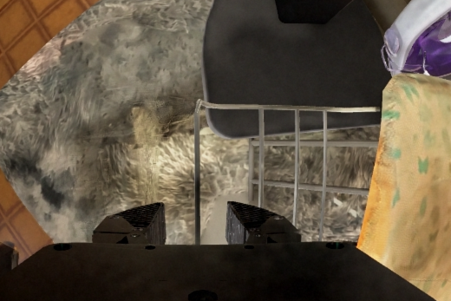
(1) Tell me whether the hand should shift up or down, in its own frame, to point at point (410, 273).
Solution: down
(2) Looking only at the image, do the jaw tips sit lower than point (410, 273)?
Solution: no
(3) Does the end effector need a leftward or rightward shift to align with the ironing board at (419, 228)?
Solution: right
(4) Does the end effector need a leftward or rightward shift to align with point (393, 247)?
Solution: right
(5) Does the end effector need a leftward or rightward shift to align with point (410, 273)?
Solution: right
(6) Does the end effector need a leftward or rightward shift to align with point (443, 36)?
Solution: right
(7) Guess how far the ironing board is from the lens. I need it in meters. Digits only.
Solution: 0.195
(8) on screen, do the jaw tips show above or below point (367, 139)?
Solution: below
